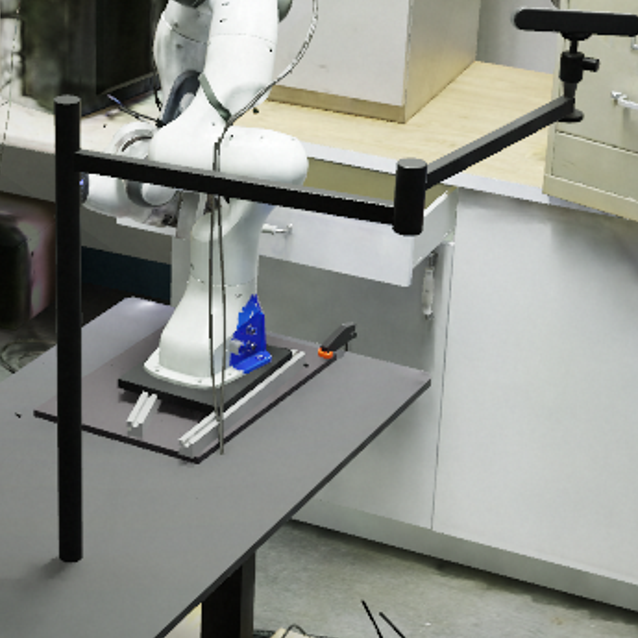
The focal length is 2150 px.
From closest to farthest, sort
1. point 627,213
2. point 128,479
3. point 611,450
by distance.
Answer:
point 128,479 < point 627,213 < point 611,450

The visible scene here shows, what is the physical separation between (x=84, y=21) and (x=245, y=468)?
1669 millimetres

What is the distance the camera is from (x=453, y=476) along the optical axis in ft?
14.126

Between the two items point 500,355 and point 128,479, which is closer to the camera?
point 128,479

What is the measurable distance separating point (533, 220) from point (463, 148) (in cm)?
131.3

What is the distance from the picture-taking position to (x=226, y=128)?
11.031 ft

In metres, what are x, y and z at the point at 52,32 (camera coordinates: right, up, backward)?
(-0.580, 0.624, -4.669)

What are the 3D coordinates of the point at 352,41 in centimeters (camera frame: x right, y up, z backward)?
(6.5, 54.1, -419.7)

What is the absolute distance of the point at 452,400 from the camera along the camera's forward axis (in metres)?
4.242

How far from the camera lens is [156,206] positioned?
12.208 ft

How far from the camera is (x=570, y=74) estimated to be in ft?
9.526

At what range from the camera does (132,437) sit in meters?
3.343

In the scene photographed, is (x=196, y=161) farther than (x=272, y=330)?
No

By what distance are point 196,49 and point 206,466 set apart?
76.7 centimetres

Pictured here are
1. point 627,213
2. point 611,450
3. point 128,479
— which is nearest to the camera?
point 128,479

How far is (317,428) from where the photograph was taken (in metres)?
3.426

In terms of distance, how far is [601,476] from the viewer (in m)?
4.165

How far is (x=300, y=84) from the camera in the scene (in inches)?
168.28

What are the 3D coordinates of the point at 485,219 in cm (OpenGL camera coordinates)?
(31.4, 18.8, -406.4)

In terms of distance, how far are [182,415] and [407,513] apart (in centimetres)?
107.7

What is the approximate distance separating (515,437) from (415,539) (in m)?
0.412

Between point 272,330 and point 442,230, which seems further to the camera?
point 272,330

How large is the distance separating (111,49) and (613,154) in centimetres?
138.0
